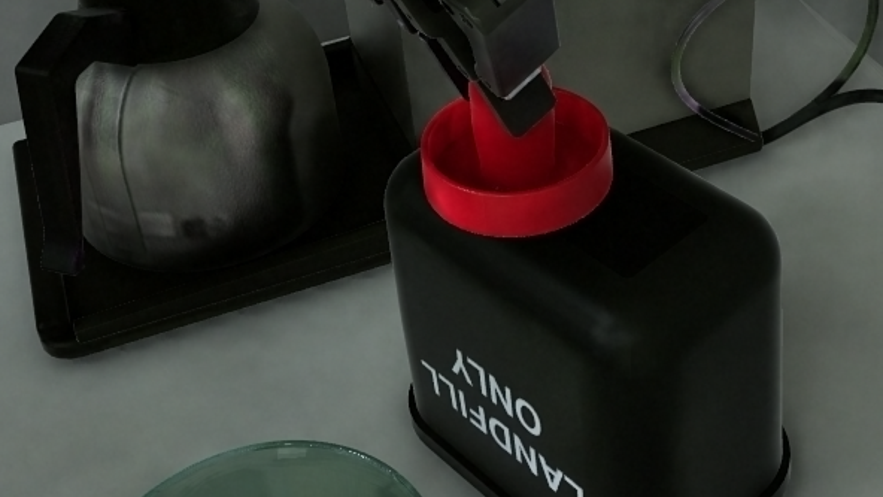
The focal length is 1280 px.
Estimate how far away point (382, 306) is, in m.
0.730
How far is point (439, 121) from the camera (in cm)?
50.8
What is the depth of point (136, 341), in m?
0.716
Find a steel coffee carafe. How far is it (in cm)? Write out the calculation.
Position in the image: (182, 60)
Endpoints: (21, 110), (329, 69)
Size in the image = sqrt((329 - 21)^2 + (110 - 69)^2) = 311 px
Actual size: about 17.4 cm
Distance from the camera = focal length * actual size / size in the image = 1280 * 17.4 / 311 = 71.6 cm
